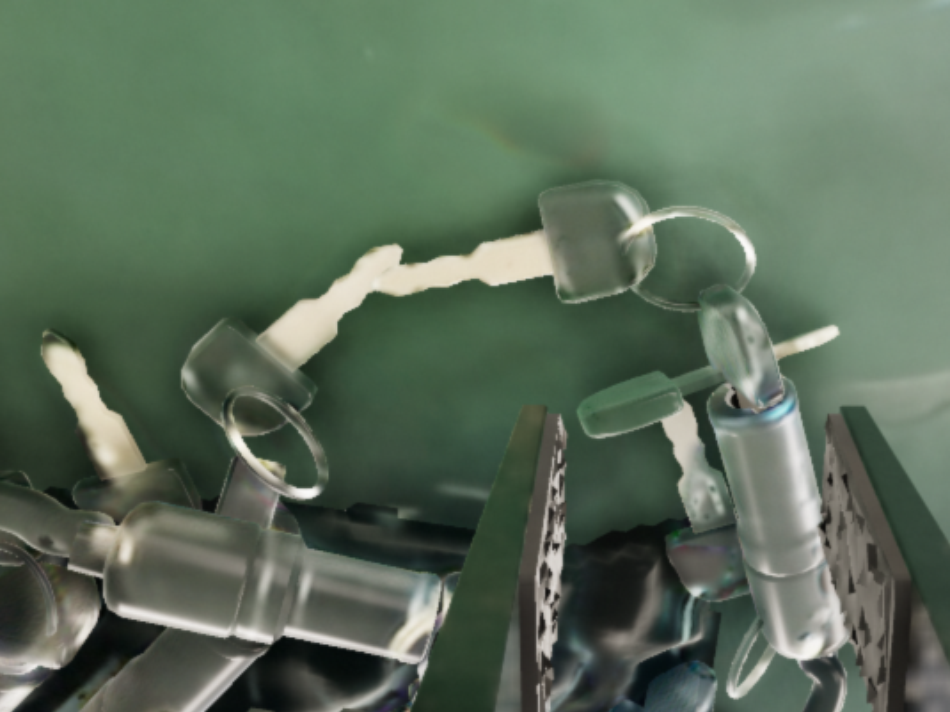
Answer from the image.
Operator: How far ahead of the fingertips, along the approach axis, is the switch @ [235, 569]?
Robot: 1.5 centimetres
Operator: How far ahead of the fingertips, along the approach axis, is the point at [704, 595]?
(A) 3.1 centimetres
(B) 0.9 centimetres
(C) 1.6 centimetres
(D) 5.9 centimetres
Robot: (D)
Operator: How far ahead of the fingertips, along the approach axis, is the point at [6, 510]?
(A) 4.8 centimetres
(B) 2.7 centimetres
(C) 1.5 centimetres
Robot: (B)
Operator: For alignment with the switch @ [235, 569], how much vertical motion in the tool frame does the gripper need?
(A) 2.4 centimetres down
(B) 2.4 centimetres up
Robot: (A)
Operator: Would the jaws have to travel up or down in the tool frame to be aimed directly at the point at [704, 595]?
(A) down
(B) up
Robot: (A)
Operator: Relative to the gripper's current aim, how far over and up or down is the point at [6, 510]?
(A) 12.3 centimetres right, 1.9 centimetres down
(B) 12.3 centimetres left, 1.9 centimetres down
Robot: (B)
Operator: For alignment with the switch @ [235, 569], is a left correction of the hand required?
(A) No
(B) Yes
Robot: (B)
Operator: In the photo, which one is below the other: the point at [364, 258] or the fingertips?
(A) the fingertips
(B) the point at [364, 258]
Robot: (A)
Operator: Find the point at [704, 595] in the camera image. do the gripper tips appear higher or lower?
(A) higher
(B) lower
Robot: (A)
